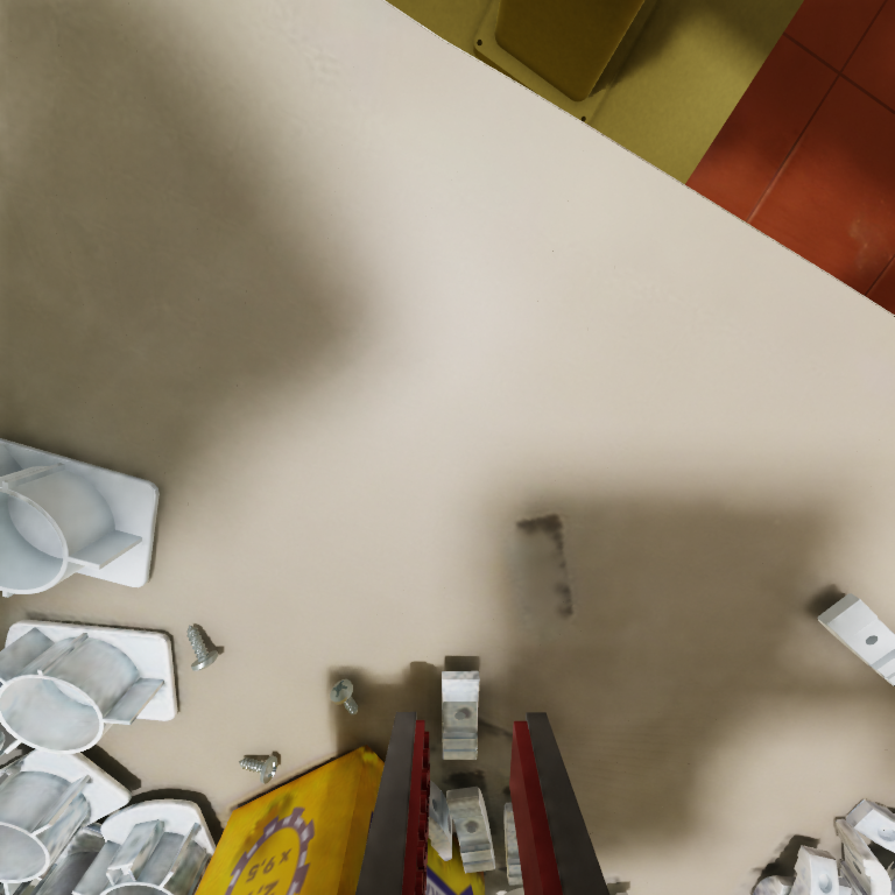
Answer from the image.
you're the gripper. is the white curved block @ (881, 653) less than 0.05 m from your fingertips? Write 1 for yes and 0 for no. 0
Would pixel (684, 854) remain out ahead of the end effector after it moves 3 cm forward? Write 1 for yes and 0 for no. 0
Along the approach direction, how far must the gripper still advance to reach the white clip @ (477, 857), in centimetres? 1.2 cm
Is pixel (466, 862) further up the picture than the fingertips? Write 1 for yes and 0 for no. 0
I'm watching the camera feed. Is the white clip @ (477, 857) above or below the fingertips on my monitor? below
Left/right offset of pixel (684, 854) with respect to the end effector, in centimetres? 7.4 cm to the right
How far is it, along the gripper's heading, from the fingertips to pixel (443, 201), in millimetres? 20 mm
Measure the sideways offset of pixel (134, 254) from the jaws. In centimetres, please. 6.7 cm to the left
